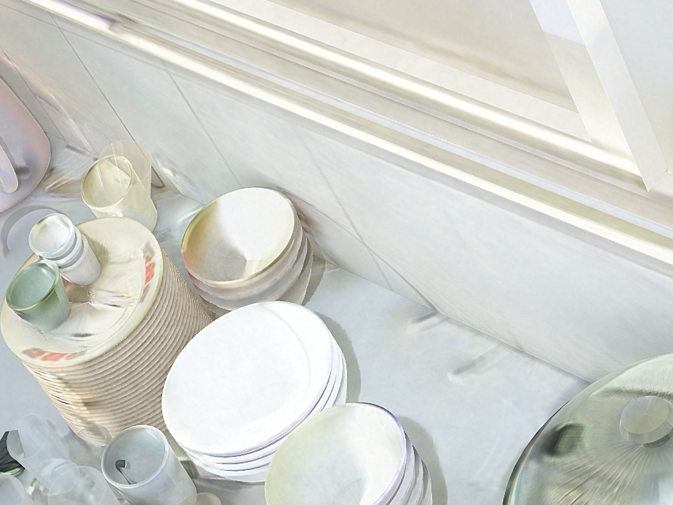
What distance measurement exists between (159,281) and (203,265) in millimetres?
124

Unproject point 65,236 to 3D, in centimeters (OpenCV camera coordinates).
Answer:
(-30.1, -1.8, 253.5)

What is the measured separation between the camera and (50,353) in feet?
8.119

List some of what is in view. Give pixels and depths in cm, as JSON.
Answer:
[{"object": "white dishes", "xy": [285, 350], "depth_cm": 250.7}, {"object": "small white cup", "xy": [50, 235], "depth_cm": 253.2}, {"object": "small white cups", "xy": [78, 272], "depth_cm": 251.9}]

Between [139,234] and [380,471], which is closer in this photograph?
[380,471]

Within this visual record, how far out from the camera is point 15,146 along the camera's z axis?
289.5 centimetres

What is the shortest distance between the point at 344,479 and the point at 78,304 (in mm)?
395

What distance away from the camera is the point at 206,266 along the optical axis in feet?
8.482

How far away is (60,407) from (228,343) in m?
0.206

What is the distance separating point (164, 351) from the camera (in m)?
2.487

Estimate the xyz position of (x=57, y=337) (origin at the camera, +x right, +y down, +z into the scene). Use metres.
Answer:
(-0.308, 0.093, 2.515)

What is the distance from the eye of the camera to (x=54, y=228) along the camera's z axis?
8.298ft

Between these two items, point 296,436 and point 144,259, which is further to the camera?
point 144,259

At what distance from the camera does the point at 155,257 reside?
2492mm

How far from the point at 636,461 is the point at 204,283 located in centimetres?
73.8

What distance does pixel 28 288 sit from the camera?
8.291 feet

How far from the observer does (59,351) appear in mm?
2481
